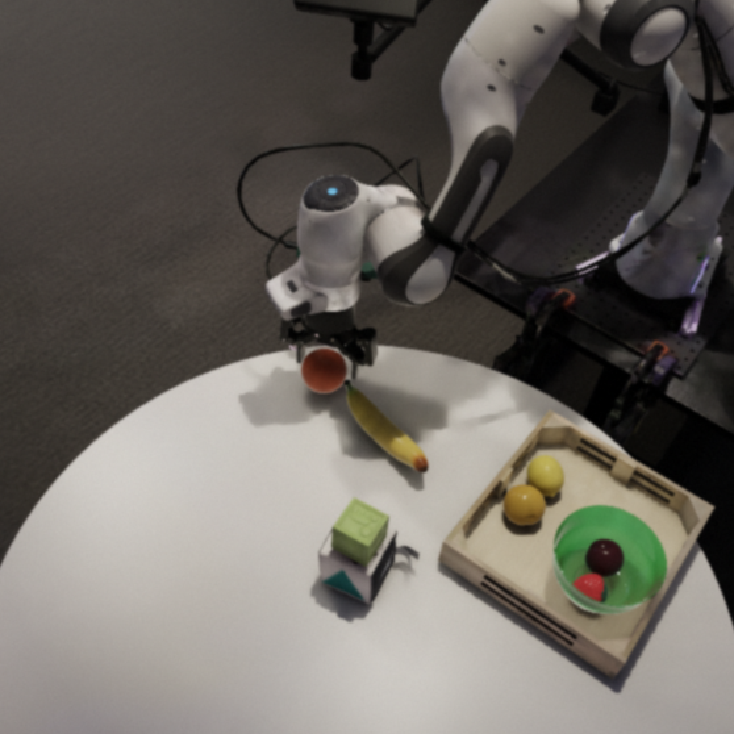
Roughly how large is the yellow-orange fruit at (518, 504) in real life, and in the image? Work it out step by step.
Physical size ≈ 5.9 cm
Endpoints: (504, 504), (545, 504)
Size in pixels = 545 - 504 = 41 px
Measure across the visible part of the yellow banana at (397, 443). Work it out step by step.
Physical size ≈ 17.2 cm
Endpoints: (347, 396), (426, 471)
Size in pixels = √((426 - 347)² + (471 - 396)²) = 109 px
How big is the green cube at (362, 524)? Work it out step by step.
Physical size ≈ 7.4 cm
Endpoints: (346, 555), (373, 506)
Size in pixels = √((373 - 346)² + (555 - 506)²) = 56 px
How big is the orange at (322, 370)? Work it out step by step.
Physical size ≈ 7.0 cm
Endpoints: (301, 370), (346, 370)
Size in pixels = 346 - 301 = 45 px
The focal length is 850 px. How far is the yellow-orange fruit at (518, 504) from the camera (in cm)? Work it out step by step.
Distance = focal length × physical size / size in pixels = 850 × 5.9 / 41 = 122.3 cm
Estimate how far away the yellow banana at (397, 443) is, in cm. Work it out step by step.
Distance = focal length × physical size / size in pixels = 850 × 17.2 / 109 = 134.1 cm
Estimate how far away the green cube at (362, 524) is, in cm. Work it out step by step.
Distance = focal length × physical size / size in pixels = 850 × 7.4 / 56 = 112.3 cm
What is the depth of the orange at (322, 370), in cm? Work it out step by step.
Distance = focal length × physical size / size in pixels = 850 × 7.0 / 45 = 132.2 cm
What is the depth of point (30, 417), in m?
2.164
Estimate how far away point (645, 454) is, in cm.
229.6
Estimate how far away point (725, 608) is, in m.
1.201
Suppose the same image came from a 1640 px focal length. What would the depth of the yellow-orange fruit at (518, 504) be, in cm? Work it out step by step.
Distance = focal length × physical size / size in pixels = 1640 × 5.9 / 41 = 236.0 cm
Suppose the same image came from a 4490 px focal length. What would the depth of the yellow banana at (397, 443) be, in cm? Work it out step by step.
Distance = focal length × physical size / size in pixels = 4490 × 17.2 / 109 = 708.5 cm
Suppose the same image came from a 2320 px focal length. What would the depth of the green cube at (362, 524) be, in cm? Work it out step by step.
Distance = focal length × physical size / size in pixels = 2320 × 7.4 / 56 = 306.6 cm
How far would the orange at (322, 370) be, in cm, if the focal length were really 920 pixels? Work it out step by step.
Distance = focal length × physical size / size in pixels = 920 × 7.0 / 45 = 143.1 cm
